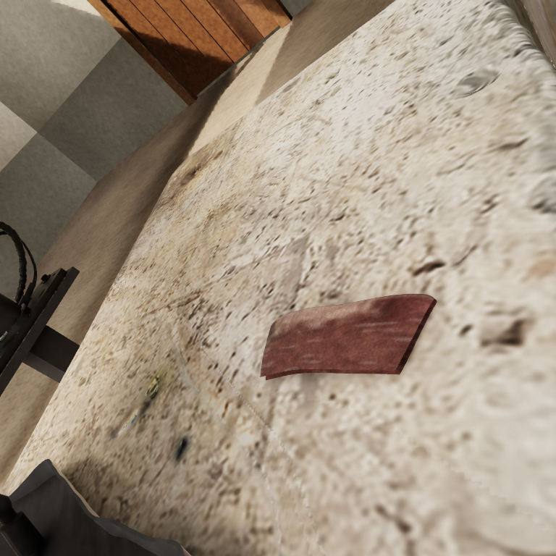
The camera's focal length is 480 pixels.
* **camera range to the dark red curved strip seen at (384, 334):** 18.6 centimetres.
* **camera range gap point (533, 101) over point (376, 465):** 6.1 centimetres.
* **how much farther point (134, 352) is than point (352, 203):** 7.8 centimetres.
